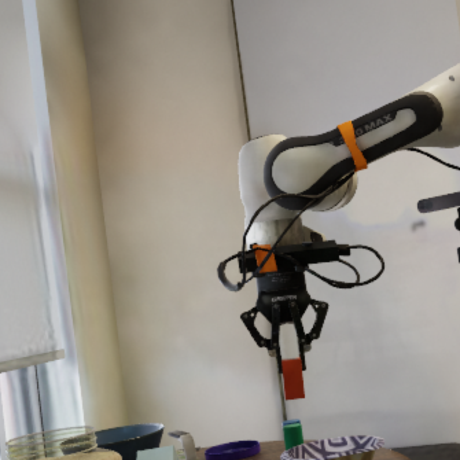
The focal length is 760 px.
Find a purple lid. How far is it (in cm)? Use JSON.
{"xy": [253, 445], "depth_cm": 134.3}
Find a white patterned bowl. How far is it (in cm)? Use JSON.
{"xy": [356, 455], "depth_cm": 103.7}
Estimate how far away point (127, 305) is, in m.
2.81
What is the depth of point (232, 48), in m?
2.79
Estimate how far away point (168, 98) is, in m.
2.82
